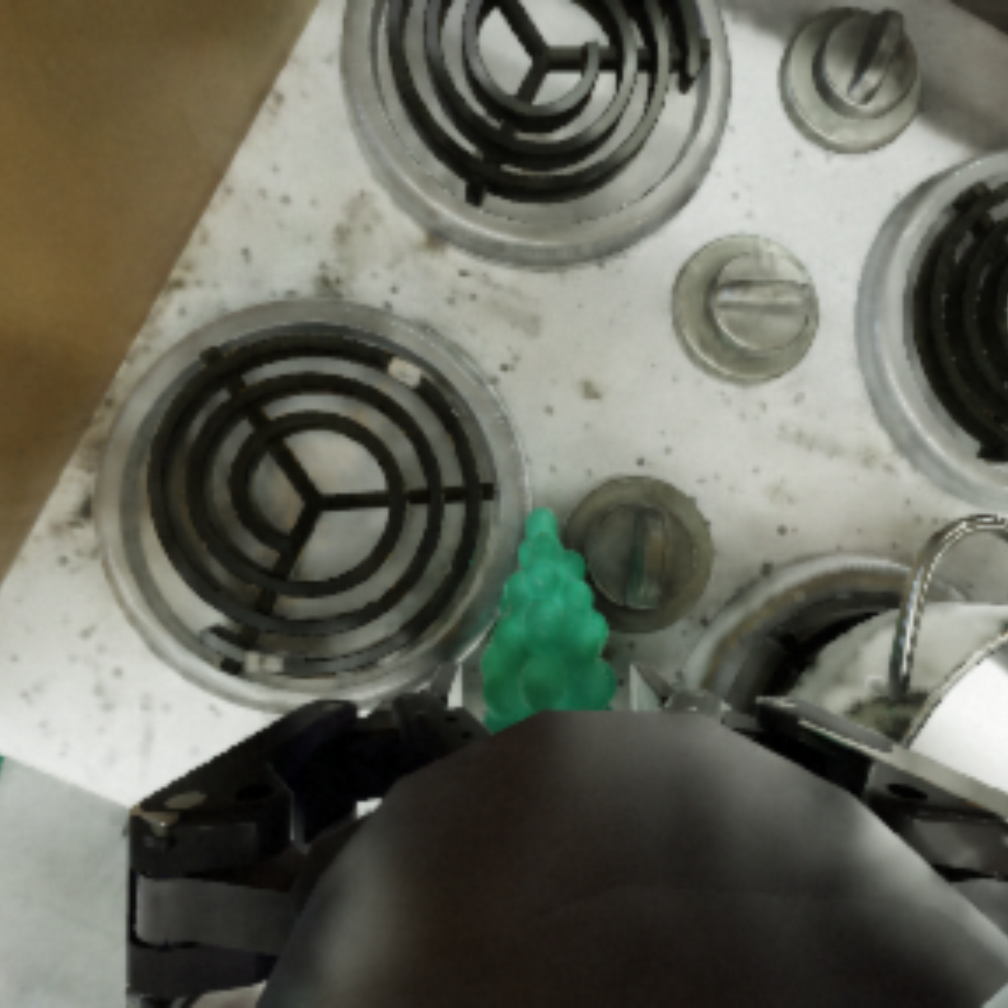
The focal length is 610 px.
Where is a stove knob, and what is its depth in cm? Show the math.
Position in the image: (743, 302)
Opposite edges: (721, 340), (796, 266)
Apparent size = sqrt((796 - 721)^2 + (340 - 266)^2) = 105 px
True size ≈ 3.6 cm
Depth = focal length * true size / apparent size = 610 * 3.6 / 105 = 20.9 cm
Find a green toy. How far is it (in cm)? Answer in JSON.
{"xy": [547, 670], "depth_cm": 16.7}
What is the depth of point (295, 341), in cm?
18.6
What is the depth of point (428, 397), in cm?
18.8
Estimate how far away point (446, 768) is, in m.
0.062
